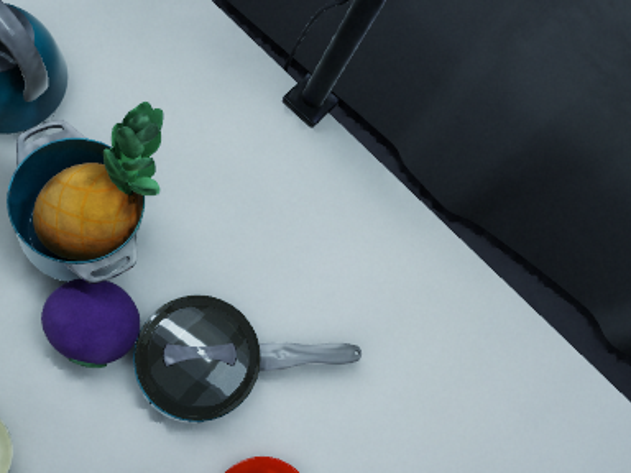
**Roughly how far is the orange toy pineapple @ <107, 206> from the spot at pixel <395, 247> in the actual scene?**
303 millimeters

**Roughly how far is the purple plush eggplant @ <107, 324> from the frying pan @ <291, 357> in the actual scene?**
170 millimeters

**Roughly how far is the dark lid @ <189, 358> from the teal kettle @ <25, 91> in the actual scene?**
282 millimeters

